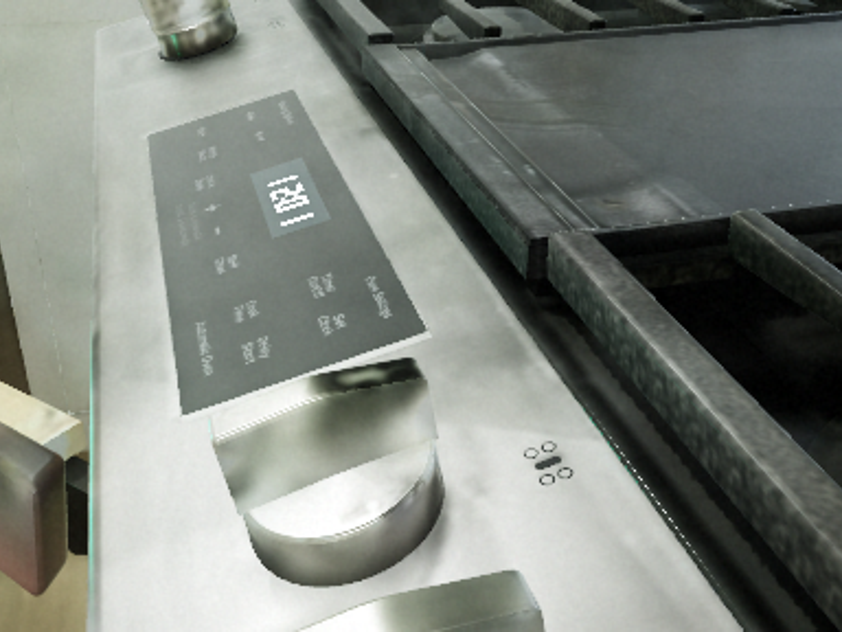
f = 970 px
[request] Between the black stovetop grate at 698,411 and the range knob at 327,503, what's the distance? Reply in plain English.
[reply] About 8.8 cm, straight-line.
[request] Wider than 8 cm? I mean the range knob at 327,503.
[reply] Nope
